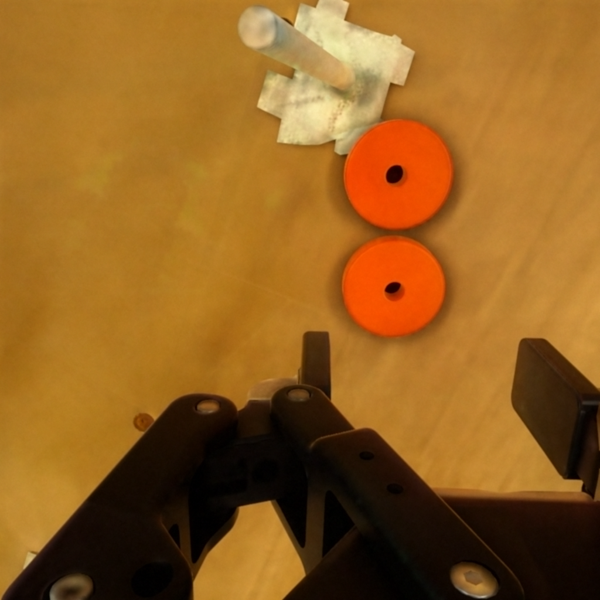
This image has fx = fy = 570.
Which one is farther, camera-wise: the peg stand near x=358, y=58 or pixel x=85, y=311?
Pixel x=85, y=311.
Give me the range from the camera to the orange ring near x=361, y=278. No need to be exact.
Approximately 21 centimeters.
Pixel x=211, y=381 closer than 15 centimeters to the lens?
No.
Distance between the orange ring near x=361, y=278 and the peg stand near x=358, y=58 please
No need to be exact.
Approximately 7 centimeters.
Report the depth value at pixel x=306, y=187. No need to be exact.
Approximately 21 centimeters.
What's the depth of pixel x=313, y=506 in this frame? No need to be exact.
Approximately 10 centimeters.
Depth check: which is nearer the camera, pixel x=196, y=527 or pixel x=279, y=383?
Pixel x=196, y=527.
